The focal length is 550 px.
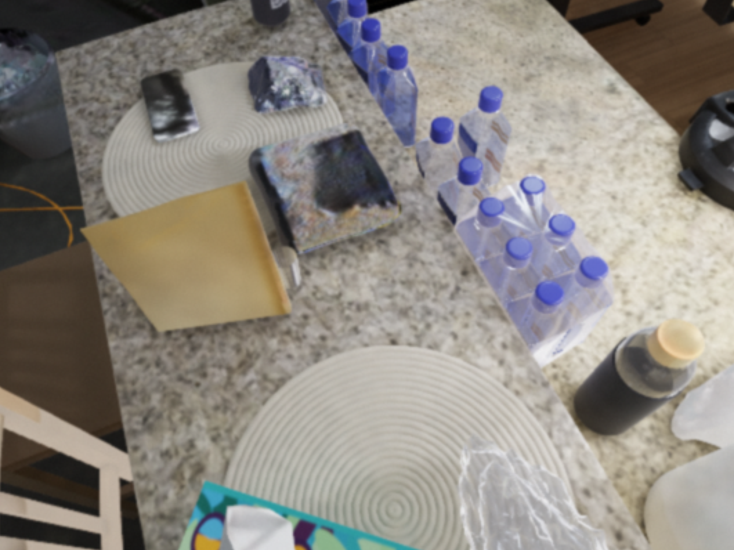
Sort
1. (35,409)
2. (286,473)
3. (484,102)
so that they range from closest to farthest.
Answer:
(286,473) → (35,409) → (484,102)

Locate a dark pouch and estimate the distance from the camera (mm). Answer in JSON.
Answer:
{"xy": [307, 177], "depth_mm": 710}

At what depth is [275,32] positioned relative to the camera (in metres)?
0.948

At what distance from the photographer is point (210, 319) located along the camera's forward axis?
2.157 ft

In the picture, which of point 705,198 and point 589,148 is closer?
point 705,198

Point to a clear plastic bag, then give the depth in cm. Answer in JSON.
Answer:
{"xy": [541, 523], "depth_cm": 44.2}

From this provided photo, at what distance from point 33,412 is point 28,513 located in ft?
0.363

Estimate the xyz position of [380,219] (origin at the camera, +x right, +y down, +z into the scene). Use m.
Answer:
(0.017, -0.071, 0.697)

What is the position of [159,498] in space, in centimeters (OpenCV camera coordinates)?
(-21.9, 23.6, 56.4)

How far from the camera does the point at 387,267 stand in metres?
0.698

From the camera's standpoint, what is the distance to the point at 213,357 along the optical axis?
643 mm

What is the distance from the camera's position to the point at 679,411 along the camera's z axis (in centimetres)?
68.4

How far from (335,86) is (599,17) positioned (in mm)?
1890

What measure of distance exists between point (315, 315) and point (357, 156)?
221mm

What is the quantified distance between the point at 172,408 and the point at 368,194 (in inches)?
13.77

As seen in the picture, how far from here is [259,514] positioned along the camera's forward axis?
1.368 feet

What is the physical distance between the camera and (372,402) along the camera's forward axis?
605 millimetres

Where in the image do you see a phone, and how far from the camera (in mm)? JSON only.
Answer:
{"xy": [159, 100], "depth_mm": 856}

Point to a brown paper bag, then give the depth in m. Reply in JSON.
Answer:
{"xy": [198, 256], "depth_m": 0.571}

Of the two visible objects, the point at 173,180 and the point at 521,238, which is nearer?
the point at 521,238

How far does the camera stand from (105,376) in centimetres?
99.9
